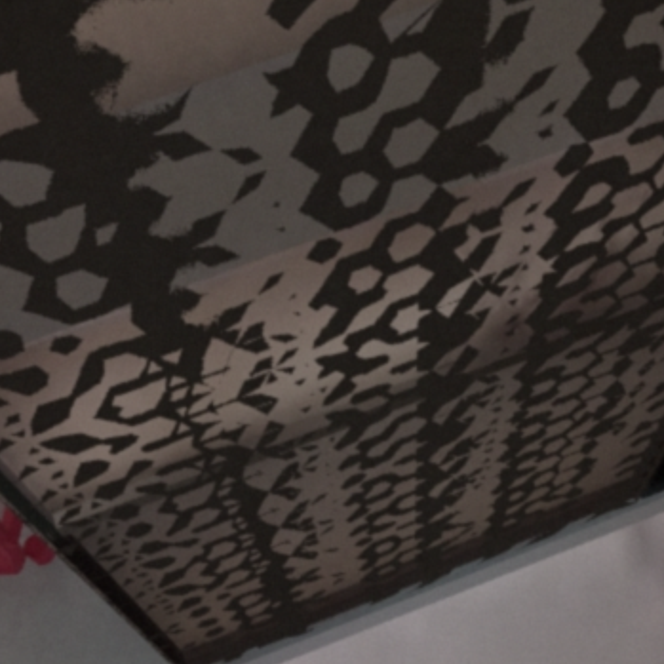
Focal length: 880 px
Query: What's the depth of the point at (33, 546) in this frame?
A. 5.5 ft
B. 3.0 ft
C. 1.6 ft
Result: A
Query: i need the depth for the point at (10, 546)
A. 5.1 ft
B. 9.3 ft
C. 2.8 ft
Result: A
Query: What distance is there between the point at (16, 554) and the point at (12, 533)?
A. 1.2 ft
B. 2.5 ft
C. 0.6 ft
D. 0.3 ft
Result: D
Query: depth from camera for the point at (35, 543)
A. 3.3 ft
B. 5.5 ft
C. 15.4 ft
D. 9.2 ft
Result: B
Query: Please tell me the depth of the point at (10, 535) as seen from the camera.
A. 3.4 ft
B. 2.3 ft
C. 5.0 ft
Result: C
Query: Compute the depth of the point at (12, 533) in camera coordinates.
A. 5.0 ft
B. 17.0 ft
C. 9.3 ft
D. 31.3 ft
Result: A
Query: Measure the straight-line distance from the point at (10, 535) to the point at (33, 546).
A. 0.8 ft
B. 0.5 ft
Result: B
